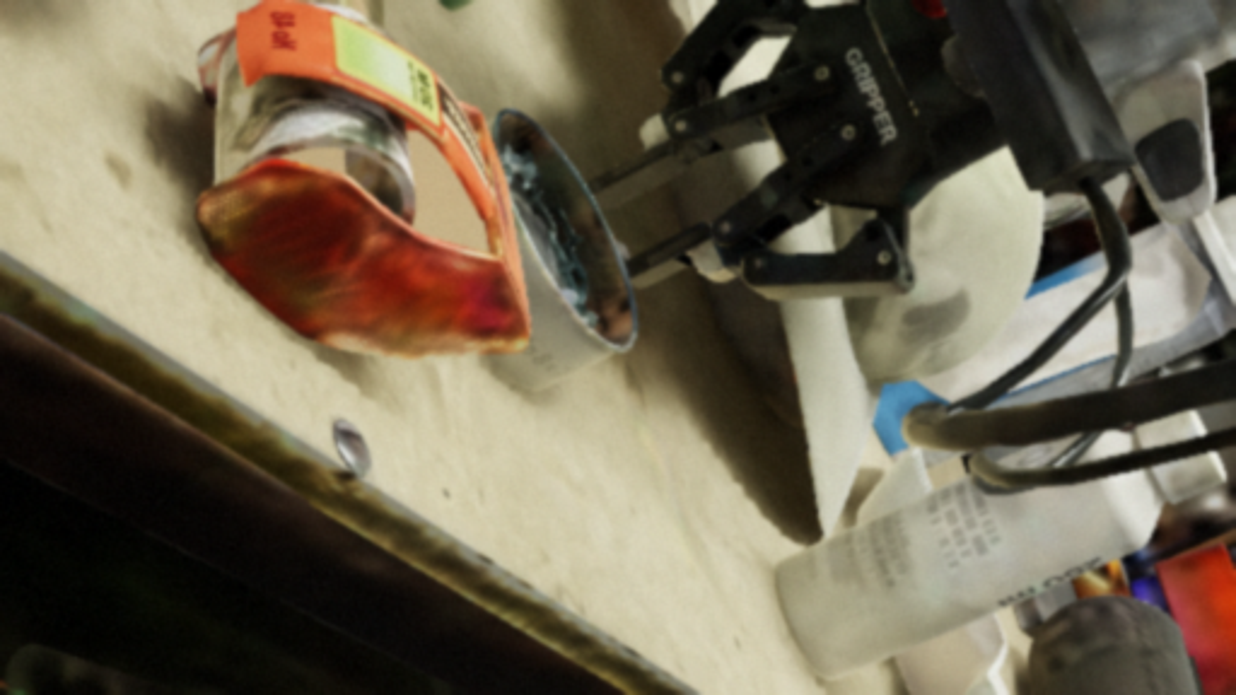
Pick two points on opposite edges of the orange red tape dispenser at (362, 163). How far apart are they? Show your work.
True size: about 8.5 cm
Edge pixels: (362, 14), (362, 351)
Apparent size = 351 - 14 = 337 px
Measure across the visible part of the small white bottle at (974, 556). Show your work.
True size: about 5.1 cm
Edge pixels: (944, 486), (997, 610)
Apparent size = sqrt((997 - 944)^2 + (610 - 486)^2) = 135 px
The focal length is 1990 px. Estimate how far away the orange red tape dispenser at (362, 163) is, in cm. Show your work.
Depth = focal length * true size / apparent size = 1990 * 8.5 / 337 = 50.2 cm
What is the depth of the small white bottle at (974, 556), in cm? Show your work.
Depth = focal length * true size / apparent size = 1990 * 5.1 / 135 = 75.2 cm
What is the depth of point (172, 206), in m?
0.475
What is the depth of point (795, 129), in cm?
72.9
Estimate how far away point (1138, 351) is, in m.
1.041
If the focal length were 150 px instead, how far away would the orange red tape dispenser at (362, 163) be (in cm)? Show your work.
Depth = focal length * true size / apparent size = 150 * 8.5 / 337 = 3.8 cm
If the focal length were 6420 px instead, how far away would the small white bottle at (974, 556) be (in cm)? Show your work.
Depth = focal length * true size / apparent size = 6420 * 5.1 / 135 = 242.5 cm
